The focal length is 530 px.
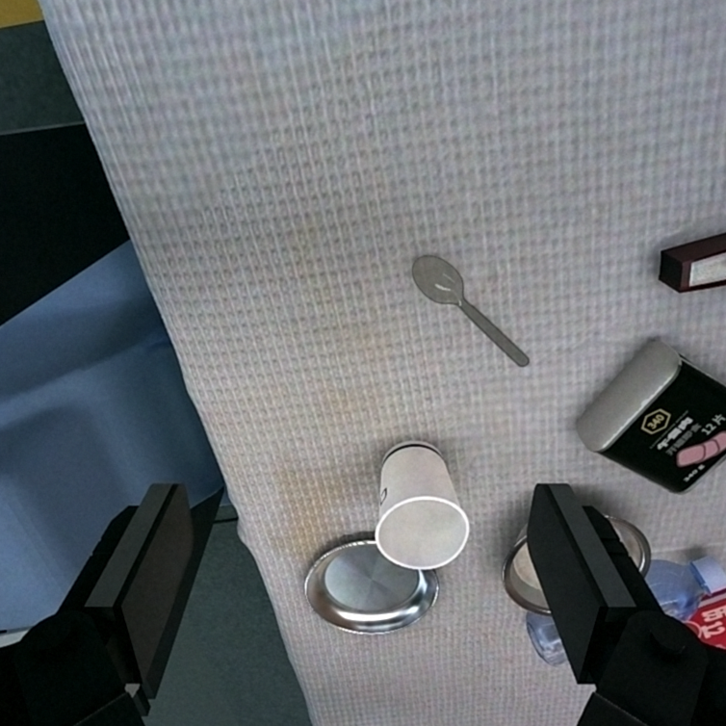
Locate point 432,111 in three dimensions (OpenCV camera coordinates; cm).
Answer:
(4.6, -16.7, 35.3)

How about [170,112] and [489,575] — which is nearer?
[170,112]

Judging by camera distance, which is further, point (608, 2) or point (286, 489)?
point (286, 489)

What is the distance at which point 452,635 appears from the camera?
0.602 m

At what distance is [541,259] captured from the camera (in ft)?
1.315

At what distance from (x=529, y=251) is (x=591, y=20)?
14.7 cm

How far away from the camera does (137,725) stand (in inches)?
2.78

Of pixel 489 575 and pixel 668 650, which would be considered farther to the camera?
pixel 489 575

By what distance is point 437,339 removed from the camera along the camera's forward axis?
431 mm

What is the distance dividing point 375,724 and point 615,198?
0.676 metres

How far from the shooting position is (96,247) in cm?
60.5

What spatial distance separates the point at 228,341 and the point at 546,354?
0.854 feet

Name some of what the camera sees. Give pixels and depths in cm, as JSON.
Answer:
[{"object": "dark red bar", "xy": [710, 269], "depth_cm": 37.4}, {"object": "white paper cup", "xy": [409, 488], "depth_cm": 41.2}, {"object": "black tin can", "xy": [651, 356], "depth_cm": 41.9}, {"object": "spoon", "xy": [443, 276], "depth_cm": 40.3}, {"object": "plate", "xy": [342, 583], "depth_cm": 55.8}]

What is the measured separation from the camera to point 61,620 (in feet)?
0.297

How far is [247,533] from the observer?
0.534 m

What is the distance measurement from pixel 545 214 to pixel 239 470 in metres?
0.338

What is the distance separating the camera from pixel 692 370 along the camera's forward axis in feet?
1.304

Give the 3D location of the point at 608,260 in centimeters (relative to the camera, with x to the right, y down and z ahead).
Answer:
(18.5, -7.7, 40.2)
